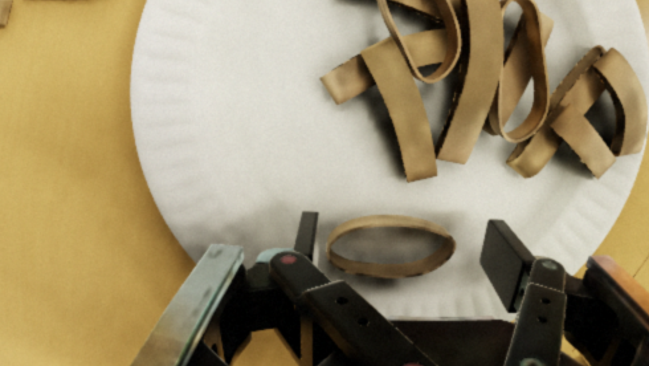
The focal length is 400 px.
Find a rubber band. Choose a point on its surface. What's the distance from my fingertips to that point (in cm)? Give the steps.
Where the fingertips would meet: at (402, 228), depth ≈ 17.1 cm
Rubber band: at (331, 257), depth ≈ 17.0 cm
Ahead = object depth - fingertip depth = 17.0 - 17.1 = -0.1 cm
Right of the fingertips ≈ -3.0 cm
Down from the fingertips ≈ 1.2 cm
Total distance = √(ahead² + right² + down²) = √((-0.1)² + (-3.0)² + 1.2²) = 3.2 cm
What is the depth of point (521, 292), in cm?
12.9
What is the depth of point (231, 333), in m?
0.12
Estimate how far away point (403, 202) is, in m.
0.17
